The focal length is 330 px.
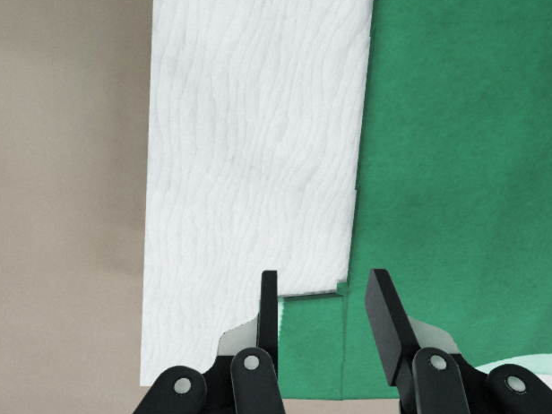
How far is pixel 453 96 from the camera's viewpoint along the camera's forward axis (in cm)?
15.2

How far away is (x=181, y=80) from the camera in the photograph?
13.9 cm

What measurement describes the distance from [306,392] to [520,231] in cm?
18.4

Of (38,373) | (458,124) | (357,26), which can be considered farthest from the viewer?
(38,373)

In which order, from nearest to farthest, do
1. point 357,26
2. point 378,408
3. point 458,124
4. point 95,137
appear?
point 357,26 < point 458,124 < point 95,137 < point 378,408

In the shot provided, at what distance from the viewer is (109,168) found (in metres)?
0.247

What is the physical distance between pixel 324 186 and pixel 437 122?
0.060 m

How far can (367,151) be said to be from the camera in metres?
0.160

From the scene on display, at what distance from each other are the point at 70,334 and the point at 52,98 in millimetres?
228

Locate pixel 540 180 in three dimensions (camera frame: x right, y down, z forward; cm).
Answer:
(14.3, -1.4, 18.1)

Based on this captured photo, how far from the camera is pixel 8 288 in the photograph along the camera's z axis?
288 millimetres

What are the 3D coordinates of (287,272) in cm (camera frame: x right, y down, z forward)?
(0.7, 3.9, 19.8)

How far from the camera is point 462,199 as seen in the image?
18.1cm

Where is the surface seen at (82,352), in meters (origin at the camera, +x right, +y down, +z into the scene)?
(-0.196, 0.148, 0.338)

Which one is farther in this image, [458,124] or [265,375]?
[458,124]

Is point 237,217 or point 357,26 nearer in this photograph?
point 357,26

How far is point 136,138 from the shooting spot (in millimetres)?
239

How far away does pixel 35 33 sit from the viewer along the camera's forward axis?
201 mm

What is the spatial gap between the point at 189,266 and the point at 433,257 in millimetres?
143

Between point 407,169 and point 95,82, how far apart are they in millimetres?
200

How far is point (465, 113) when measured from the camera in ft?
0.514

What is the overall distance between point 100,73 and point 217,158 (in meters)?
0.121
